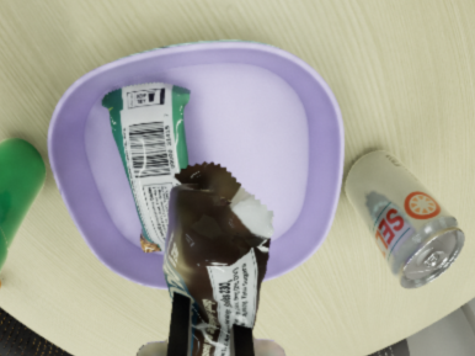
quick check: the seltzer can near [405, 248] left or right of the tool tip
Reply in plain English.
Right, that's it.
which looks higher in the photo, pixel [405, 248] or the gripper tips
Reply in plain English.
Pixel [405, 248] is higher in the photo.
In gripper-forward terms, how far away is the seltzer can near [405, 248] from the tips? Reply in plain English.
Estimated 19mm.
